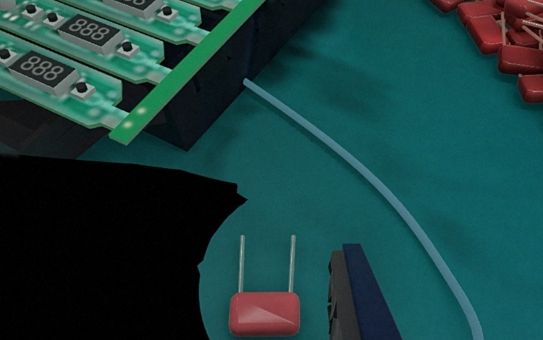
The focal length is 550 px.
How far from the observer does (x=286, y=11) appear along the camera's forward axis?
0.186 m

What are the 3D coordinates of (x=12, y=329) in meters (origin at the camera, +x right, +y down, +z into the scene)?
(-0.008, 0.005, 0.019)

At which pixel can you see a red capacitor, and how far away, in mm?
(256,322), 127 mm

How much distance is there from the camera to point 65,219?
0.018 m

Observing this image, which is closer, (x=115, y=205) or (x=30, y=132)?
(x=115, y=205)

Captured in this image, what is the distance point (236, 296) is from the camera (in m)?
0.131

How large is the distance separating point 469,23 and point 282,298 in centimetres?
12.1

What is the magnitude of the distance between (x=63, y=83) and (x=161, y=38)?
0.094 feet

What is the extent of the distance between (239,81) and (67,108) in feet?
0.192

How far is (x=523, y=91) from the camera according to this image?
167 mm

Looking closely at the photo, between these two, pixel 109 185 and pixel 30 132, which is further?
pixel 30 132

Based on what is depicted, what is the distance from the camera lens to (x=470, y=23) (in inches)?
7.40

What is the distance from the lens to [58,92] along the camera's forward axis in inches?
5.36

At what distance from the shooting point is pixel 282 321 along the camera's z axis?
127 millimetres

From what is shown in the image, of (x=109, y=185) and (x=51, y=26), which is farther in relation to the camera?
(x=51, y=26)

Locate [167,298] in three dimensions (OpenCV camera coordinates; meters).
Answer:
(-0.003, 0.004, 0.017)

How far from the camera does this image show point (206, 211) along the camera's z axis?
1.8cm
